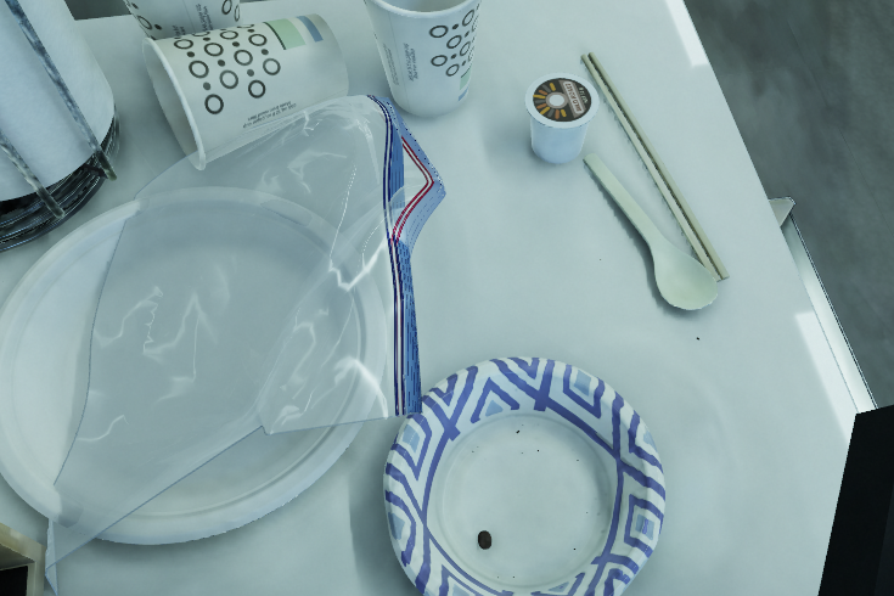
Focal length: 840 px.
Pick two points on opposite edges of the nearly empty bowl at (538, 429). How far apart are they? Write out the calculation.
Actual span ≈ 14.9 cm
Edges: (390, 450), (657, 539)
Span in pixels = √((657 - 390)² + (539 - 450)²) = 281 px
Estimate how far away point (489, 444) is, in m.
0.497
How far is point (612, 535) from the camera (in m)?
0.462
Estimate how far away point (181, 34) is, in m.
0.572
